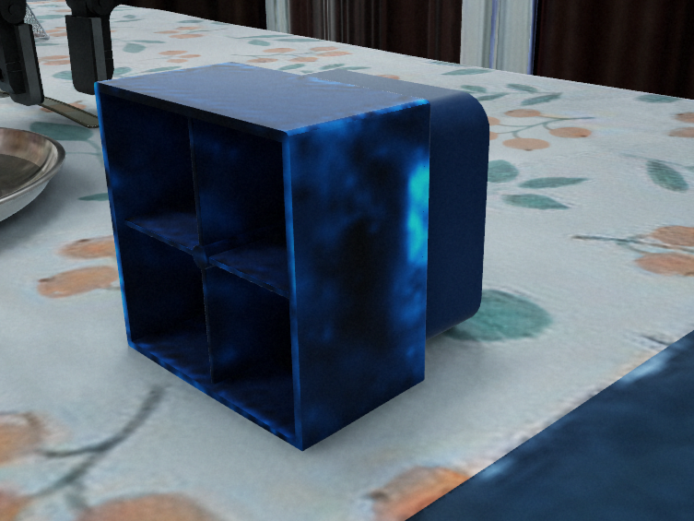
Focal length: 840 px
How do the blue box near (305,247) and the spot at (389,84) compare, which is closer to the camera?
a) the blue box near (305,247)
b) the spot at (389,84)
a)
How do the spot at (263,268) and the spot at (318,140) compare, which is closer to the camera?
a) the spot at (263,268)
b) the spot at (318,140)
b)
How do the spot at (266,504) and the spot at (619,295) compare, which is closer to the camera?
a) the spot at (619,295)
b) the spot at (266,504)
b)
How do the spot at (392,514) and the spot at (246,425) compare, which is closer to the camera?
a) the spot at (246,425)
b) the spot at (392,514)
b)
